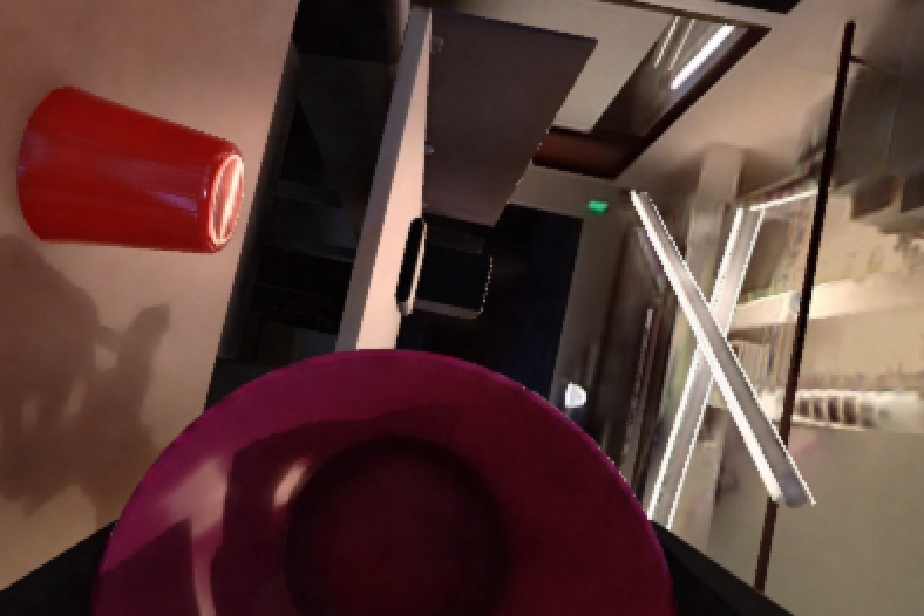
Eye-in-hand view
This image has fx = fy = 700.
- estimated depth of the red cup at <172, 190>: 12 inches
